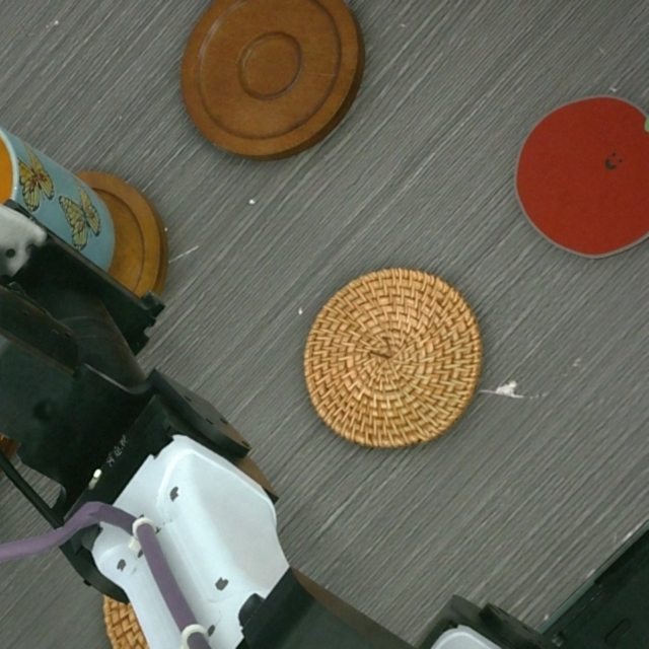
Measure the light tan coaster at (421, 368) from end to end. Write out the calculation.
True size ≈ 9.8 cm
Endpoints: (384, 268), (402, 448)
Size in pixels = √((402 − 384)² + (448 − 268)²) = 181 px
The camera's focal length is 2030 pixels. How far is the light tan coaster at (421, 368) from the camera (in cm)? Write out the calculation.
Distance = focal length × true size / size in pixels = 2030 × 9.8 / 181 = 109.9 cm
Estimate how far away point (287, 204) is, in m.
1.14
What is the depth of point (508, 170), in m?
1.08
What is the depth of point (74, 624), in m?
1.14
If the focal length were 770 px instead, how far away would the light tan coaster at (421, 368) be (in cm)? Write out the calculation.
Distance = focal length × true size / size in pixels = 770 × 9.8 / 181 = 41.7 cm
